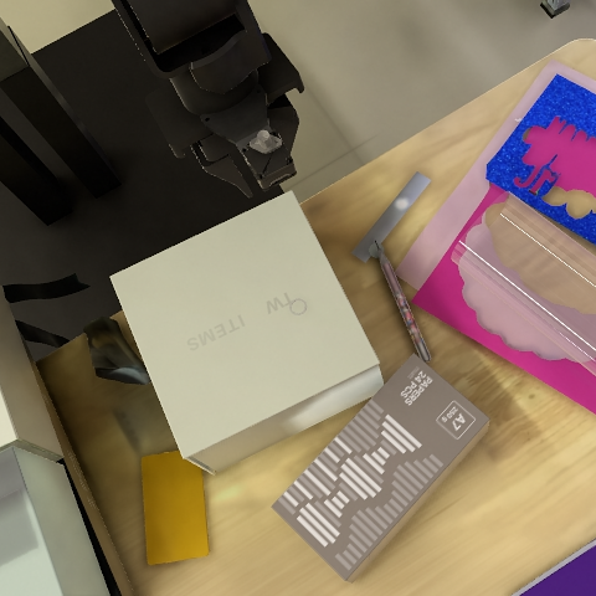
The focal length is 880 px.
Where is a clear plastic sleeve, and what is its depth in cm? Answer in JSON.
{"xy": [504, 263], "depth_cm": 83.7}
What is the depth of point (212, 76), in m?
0.565
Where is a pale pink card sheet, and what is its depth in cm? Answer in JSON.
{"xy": [463, 206], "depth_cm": 92.0}
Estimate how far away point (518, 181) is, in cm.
92.3
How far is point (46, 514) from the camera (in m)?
0.718
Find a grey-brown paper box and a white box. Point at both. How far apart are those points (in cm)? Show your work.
Grey-brown paper box: pixel (391, 443), depth ≈ 78.9 cm
White box: pixel (215, 340), depth ≈ 78.9 cm
Offset across the image ≈ 18.4 cm
Depth offset = 78.9 - 78.9 = 0.0 cm
Distance = √(offset across the image² + depth offset²) = √(18.4² + 0.0²) = 18.4 cm
